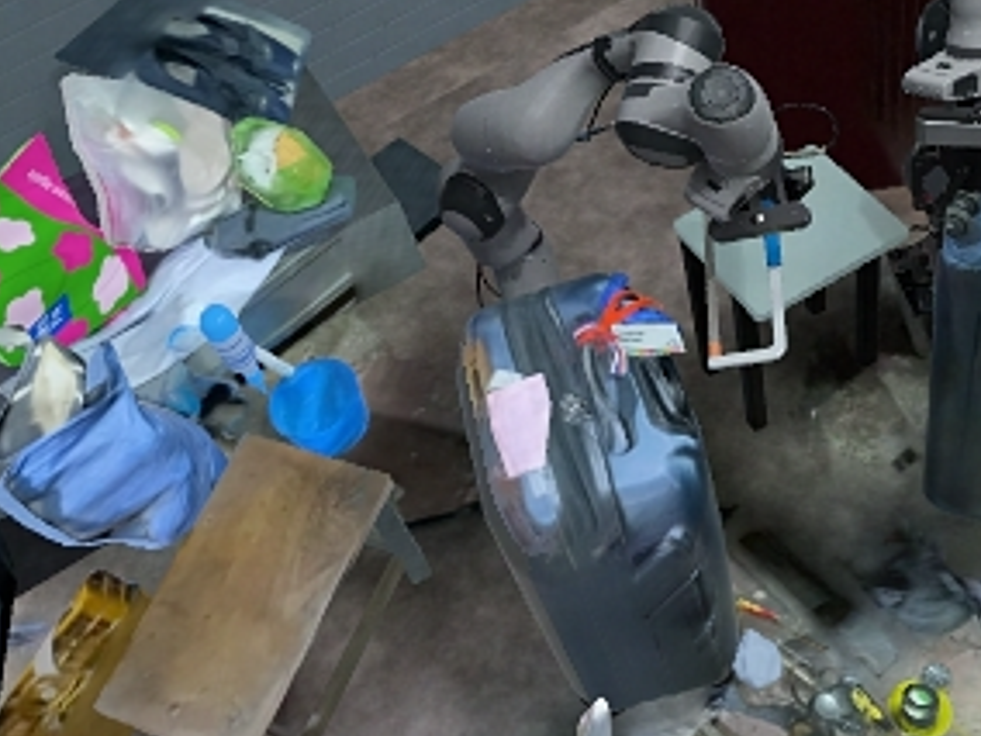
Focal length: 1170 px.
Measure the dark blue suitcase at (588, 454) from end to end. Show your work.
True span: about 64.2 cm
Endpoints: (553, 283), (641, 704)
Span in the image = sqrt((641 - 553)^2 + (704 - 283)^2) = 430 px
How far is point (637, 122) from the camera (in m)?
1.326
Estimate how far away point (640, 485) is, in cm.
139.9
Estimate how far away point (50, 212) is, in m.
2.122
